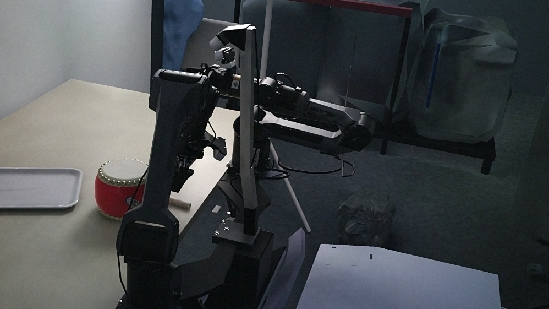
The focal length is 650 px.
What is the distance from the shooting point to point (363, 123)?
5.108 ft

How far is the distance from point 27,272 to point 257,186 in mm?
596

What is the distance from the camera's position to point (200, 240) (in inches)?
109.13

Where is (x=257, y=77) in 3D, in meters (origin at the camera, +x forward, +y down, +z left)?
(1.295, -0.154, 0.034)

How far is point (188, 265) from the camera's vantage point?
1.320 metres

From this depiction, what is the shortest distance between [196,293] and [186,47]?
201.9 cm

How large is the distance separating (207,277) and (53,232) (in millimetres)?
376

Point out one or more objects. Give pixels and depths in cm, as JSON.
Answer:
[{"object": "white tray", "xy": [64, 196], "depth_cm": 154.6}]

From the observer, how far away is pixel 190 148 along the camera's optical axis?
1.476 m

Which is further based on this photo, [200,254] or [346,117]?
[200,254]

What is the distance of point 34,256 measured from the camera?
132.7 cm

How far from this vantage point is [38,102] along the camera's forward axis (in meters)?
2.047

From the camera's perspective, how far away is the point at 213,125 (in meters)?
2.017

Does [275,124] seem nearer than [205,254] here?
Yes

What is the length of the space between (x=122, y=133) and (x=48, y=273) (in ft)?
2.246

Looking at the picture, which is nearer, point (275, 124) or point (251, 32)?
point (251, 32)

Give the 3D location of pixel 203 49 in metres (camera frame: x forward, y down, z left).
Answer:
(3.067, -0.497, 0.335)

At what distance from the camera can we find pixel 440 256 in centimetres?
285.0
